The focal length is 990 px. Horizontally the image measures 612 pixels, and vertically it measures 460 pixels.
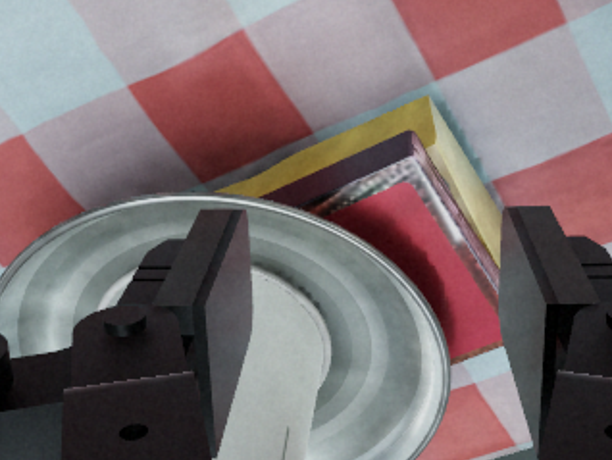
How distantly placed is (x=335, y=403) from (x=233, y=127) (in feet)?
0.311

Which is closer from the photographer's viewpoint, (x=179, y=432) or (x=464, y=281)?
(x=179, y=432)

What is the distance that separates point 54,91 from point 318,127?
7.9cm

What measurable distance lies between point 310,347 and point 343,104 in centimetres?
7.2

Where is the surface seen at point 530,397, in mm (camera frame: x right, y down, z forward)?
(30, 22, 131)

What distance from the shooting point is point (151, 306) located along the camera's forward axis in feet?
0.390

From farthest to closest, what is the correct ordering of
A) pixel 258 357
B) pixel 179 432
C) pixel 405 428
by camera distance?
pixel 405 428, pixel 258 357, pixel 179 432

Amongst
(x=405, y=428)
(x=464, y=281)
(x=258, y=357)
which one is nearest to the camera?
(x=258, y=357)

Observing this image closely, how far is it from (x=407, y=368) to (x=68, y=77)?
13.4 centimetres

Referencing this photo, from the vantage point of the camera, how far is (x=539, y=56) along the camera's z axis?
27.8cm

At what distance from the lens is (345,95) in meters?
0.290

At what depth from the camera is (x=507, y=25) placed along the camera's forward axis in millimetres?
274

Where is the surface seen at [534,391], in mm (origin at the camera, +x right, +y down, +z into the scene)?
(30, 21, 128)

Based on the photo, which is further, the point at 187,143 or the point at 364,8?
the point at 187,143

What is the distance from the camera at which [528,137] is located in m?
0.297

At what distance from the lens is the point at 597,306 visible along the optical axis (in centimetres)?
11.5

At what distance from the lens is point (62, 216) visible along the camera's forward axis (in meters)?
0.324

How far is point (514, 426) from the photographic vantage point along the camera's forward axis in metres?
0.376

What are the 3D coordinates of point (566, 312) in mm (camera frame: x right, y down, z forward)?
(31, 10, 118)

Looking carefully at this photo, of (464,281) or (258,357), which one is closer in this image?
(258,357)

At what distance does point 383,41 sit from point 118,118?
0.274ft

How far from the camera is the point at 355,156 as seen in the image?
0.276 m

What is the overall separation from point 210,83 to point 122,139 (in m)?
0.037
